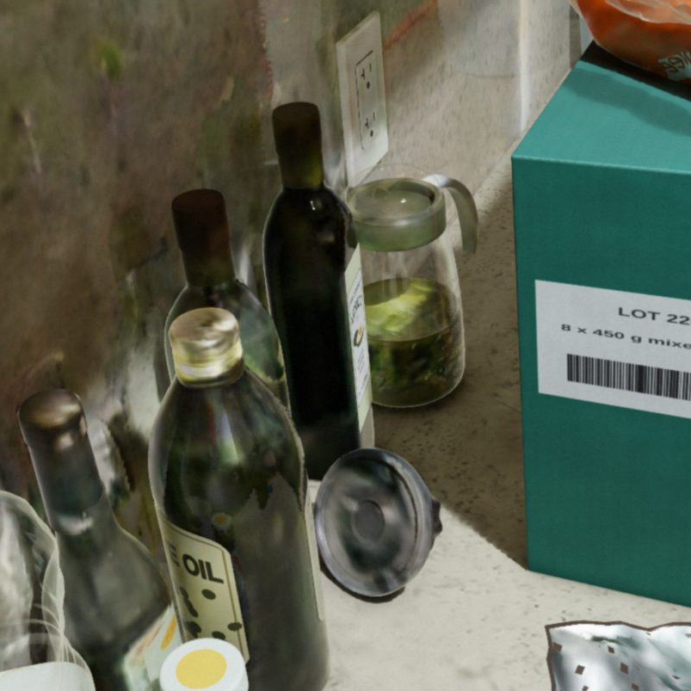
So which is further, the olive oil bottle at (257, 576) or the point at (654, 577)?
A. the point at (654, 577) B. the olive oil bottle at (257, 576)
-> A. the point at (654, 577)
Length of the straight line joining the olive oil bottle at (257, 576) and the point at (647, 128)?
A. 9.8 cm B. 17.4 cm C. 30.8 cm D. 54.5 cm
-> C. 30.8 cm
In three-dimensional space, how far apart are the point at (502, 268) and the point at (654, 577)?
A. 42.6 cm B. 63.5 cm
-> A. 42.6 cm
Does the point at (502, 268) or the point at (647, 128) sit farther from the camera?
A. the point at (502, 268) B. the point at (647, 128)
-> A. the point at (502, 268)
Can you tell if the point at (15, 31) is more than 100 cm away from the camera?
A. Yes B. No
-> B. No
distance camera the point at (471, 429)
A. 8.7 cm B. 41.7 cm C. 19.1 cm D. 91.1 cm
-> D. 91.1 cm
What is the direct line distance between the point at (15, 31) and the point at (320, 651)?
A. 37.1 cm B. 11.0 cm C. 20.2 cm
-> A. 37.1 cm
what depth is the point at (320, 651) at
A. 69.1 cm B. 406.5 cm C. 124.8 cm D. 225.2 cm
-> A. 69.1 cm
